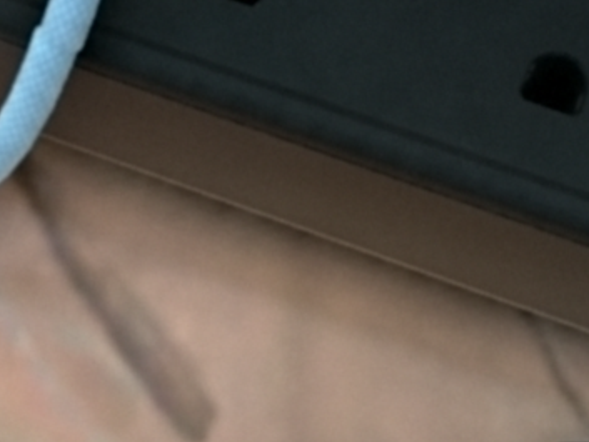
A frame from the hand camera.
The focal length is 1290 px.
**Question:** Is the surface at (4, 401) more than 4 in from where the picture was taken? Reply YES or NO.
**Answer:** YES.

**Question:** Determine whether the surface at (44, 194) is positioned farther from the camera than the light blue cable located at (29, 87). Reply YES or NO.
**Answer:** YES.

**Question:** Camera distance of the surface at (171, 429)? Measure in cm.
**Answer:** ~13.5 cm.

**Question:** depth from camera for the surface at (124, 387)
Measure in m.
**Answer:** ~0.136 m.

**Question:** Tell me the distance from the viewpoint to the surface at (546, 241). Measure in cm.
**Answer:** ~11.6 cm.

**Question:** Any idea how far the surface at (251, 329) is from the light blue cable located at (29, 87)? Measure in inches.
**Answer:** ~1.6 in.

